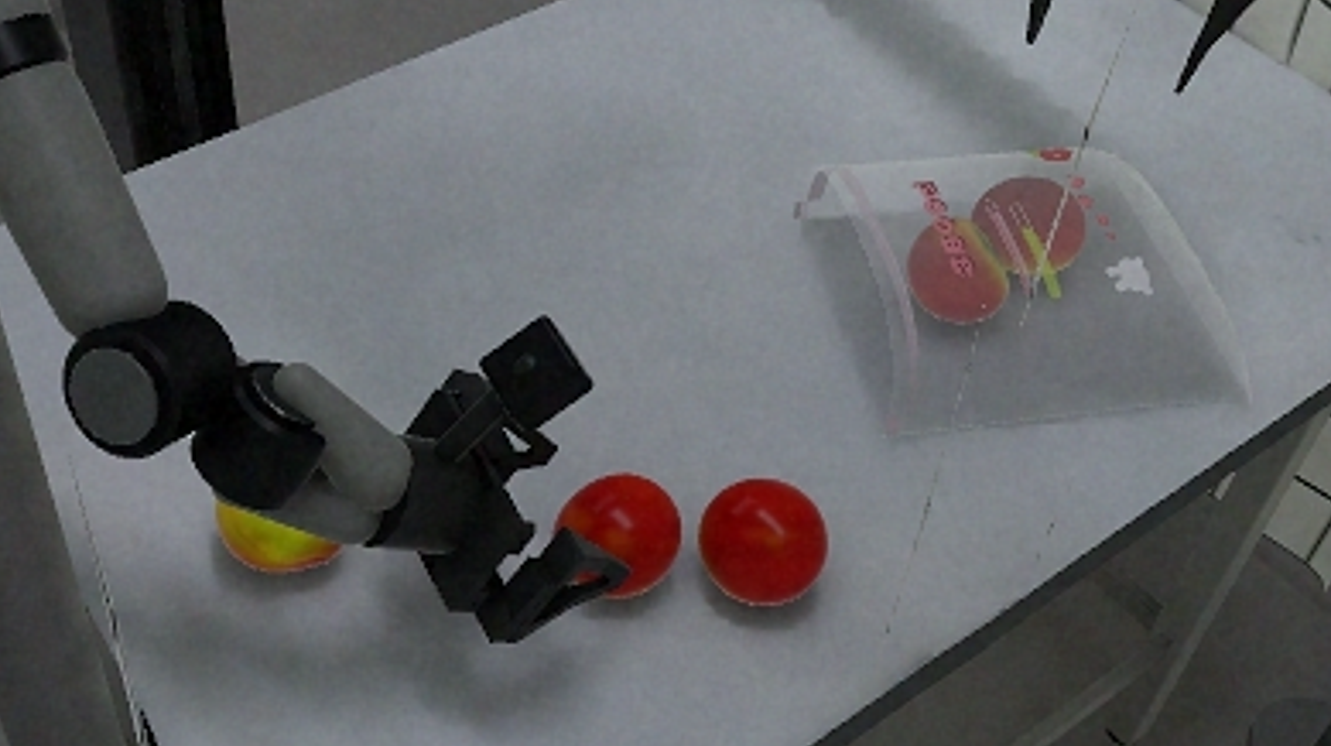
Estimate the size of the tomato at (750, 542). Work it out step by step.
Real size ≈ 7.1 cm
Edge pixels: (698, 542), (828, 542)
Size in the image = 828 - 698 = 130 px
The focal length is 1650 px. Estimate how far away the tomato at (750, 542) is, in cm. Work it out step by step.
Depth = focal length * real size / size in the image = 1650 * 7.1 / 130 = 90.1 cm
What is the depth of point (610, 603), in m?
0.926
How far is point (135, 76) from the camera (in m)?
1.354
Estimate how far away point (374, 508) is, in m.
0.792
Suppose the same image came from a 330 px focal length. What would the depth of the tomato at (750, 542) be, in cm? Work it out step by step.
Depth = focal length * real size / size in the image = 330 * 7.1 / 130 = 18.0 cm
